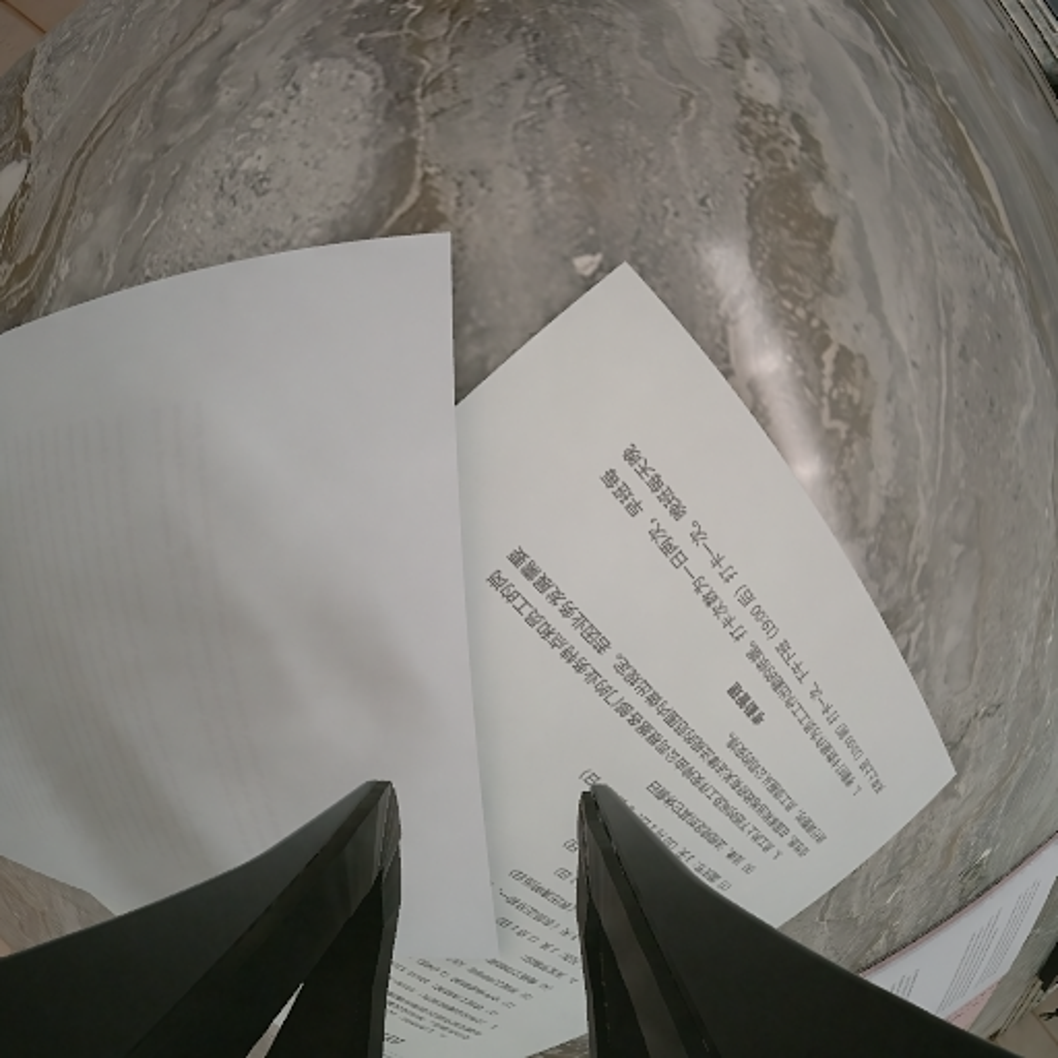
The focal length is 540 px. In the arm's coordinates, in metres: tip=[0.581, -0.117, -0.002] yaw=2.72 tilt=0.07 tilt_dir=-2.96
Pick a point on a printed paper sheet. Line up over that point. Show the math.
Printed paper sheet: pixel (982, 932)
Spot straight below the gripper: (495, 687)
Offset right in the image ≈ 0.281 m
Offset up in the image ≈ -0.213 m
Image right, in the arm's axes = (cos(yaw), sin(yaw)) = (cos(2.72), sin(2.72)) = (-0.912, 0.409)
Image up, in the arm's axes = (-sin(yaw), cos(yaw)) = (-0.409, -0.912)
Move = offset right * image right + offset up * image up = 0.281 * (-0.912, 0.409) + (-0.213) * (-0.409, -0.912) = (-0.169, 0.309) m
Goal = tip + move = (0.581, -0.117) + (-0.169, 0.309) = (0.412, 0.192) m
Length of the move = sqrt((-0.169)^2 + 0.309^2) = 0.352 m
Lined up before the move (within 0.02 m)? 0.352 >= 0.02, so no
